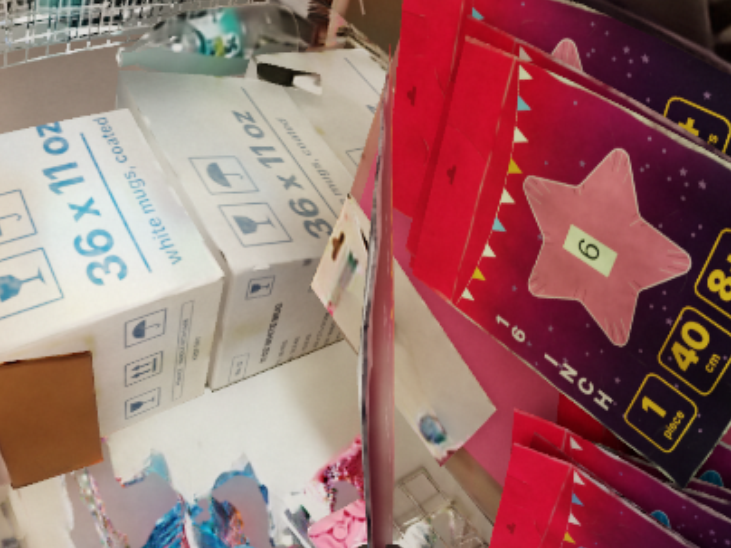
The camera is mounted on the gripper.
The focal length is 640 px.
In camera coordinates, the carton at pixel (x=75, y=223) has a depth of 701 millimetres.
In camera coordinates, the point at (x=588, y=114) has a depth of 301 millimetres.
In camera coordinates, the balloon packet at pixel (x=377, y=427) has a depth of 86 millimetres.
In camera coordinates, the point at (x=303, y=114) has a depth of 1089 millimetres.
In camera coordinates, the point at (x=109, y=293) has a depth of 667 millimetres.
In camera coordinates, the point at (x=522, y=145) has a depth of 340 millimetres.
